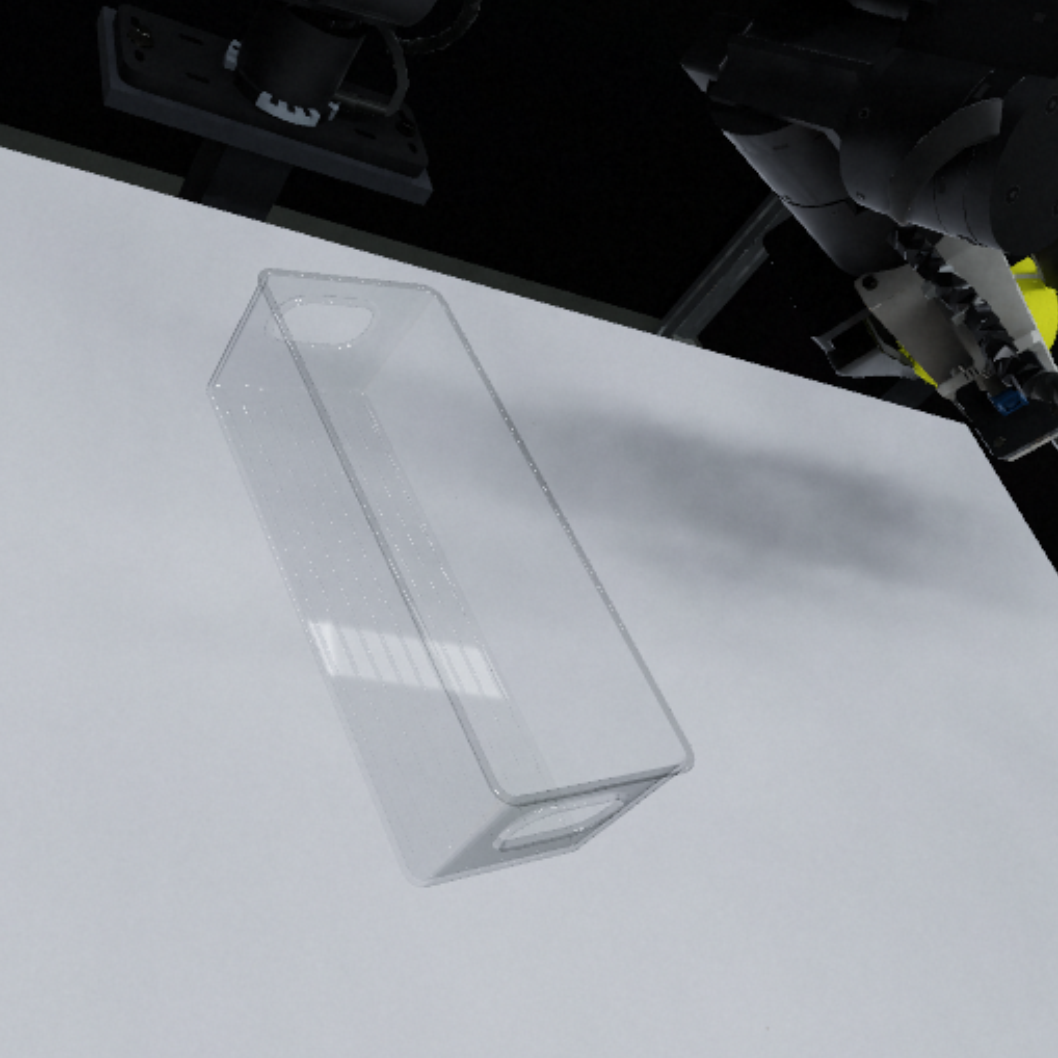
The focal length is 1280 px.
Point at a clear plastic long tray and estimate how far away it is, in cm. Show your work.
Location: (535, 668)
Edges: (245, 307), (548, 858)
Apparent size = √((548 - 245)² + (858 - 307)²) = 629 px
True size ≈ 26.3 cm
Distance from the camera = focal length · true size / apparent size = 1280 · 26.3 / 629 = 53.5 cm
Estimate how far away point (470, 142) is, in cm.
195.0
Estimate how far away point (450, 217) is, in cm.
205.5
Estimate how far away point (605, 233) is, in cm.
213.4
